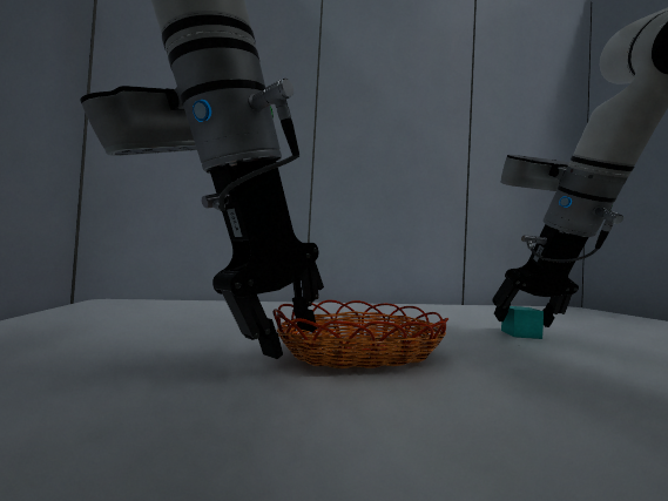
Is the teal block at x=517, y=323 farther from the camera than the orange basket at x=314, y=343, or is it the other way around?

The teal block

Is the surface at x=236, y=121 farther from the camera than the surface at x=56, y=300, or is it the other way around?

The surface at x=56, y=300

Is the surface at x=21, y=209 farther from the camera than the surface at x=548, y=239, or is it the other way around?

The surface at x=21, y=209

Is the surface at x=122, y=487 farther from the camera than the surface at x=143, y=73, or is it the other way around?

The surface at x=143, y=73

